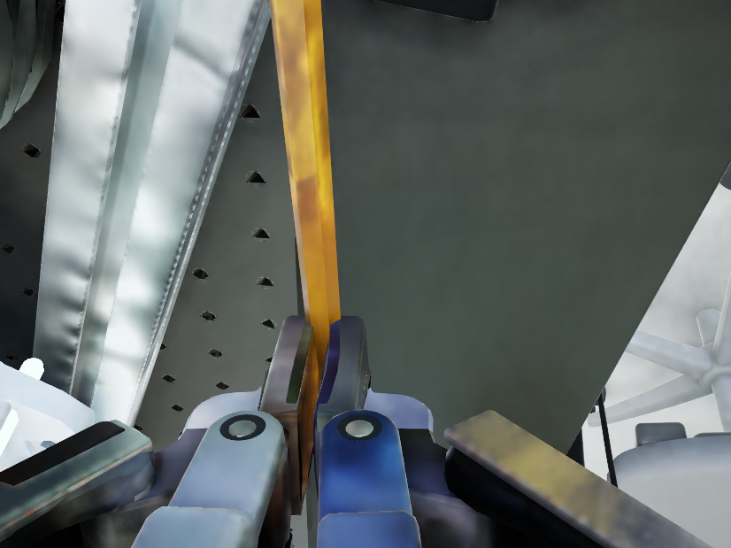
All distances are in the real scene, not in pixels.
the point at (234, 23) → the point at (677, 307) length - 1331 millimeters
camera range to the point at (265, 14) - 170 millimeters
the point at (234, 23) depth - 146 millimeters
